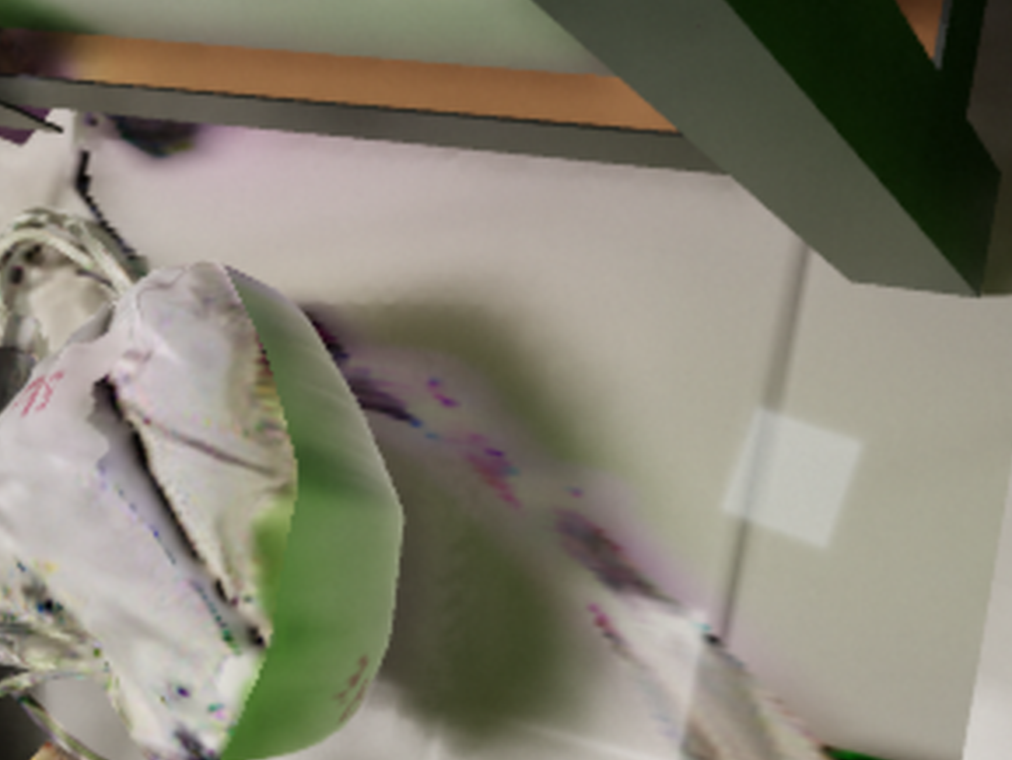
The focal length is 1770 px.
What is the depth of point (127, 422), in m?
0.47
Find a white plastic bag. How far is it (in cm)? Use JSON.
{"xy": [155, 541], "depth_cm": 45.4}
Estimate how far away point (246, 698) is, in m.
0.43
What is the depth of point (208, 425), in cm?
45.9
